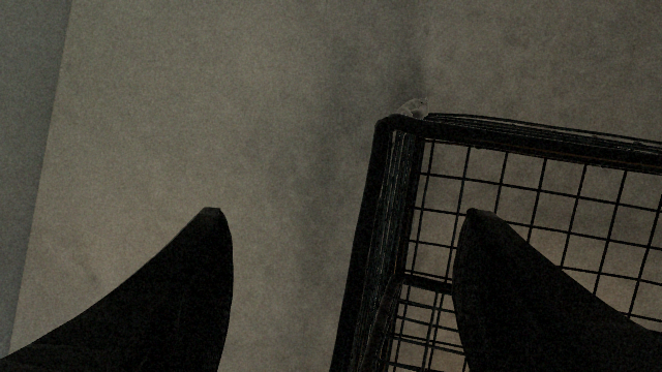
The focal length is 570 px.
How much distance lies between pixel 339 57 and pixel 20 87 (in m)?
0.14

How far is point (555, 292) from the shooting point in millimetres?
85

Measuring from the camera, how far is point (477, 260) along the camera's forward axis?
104 mm

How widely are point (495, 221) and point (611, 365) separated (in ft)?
0.14

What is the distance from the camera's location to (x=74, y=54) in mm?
276

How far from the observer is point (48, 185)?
294 millimetres

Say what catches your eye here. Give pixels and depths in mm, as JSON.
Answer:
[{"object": "black wire rack", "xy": [409, 124], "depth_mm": 125}]

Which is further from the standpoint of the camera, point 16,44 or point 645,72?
point 16,44

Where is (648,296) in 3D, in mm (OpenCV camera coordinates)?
(132, 46, 239)

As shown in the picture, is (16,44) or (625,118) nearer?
(625,118)

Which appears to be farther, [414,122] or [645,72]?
[645,72]

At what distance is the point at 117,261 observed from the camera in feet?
0.97

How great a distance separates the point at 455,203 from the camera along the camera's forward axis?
9.80 inches

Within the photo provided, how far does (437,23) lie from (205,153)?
4.74 inches

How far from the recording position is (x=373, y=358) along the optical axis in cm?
15.8

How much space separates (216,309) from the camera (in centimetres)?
10.9

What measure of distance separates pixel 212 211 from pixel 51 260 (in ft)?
0.75

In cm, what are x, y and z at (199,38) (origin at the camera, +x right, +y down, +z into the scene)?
(-6.0, -6.7, 26.0)
